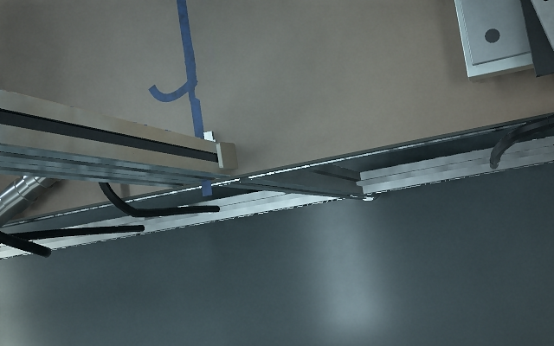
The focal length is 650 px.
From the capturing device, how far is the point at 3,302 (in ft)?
5.26

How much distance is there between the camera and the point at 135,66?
630 millimetres

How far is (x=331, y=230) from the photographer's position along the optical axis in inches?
52.58

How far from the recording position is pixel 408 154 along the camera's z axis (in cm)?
129.2

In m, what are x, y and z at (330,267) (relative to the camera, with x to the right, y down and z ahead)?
(0.109, 0.194, 1.332)

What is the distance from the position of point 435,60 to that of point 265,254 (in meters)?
0.90

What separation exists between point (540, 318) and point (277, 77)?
2.814 feet

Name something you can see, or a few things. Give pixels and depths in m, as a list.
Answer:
- black cable [109,195]: 0.607 m

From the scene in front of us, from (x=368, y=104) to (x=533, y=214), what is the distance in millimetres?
781

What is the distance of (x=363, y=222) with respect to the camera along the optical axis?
1314 millimetres

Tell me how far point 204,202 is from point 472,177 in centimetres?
51.6

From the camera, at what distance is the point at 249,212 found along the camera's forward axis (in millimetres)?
1215

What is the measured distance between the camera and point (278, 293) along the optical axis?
136.6 cm

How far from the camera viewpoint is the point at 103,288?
1.51 m

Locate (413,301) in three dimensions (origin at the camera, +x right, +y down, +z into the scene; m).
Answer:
(0.267, 0.252, 1.272)

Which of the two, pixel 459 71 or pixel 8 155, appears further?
pixel 459 71

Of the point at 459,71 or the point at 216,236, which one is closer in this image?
the point at 459,71

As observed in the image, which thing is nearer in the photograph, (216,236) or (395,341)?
(395,341)
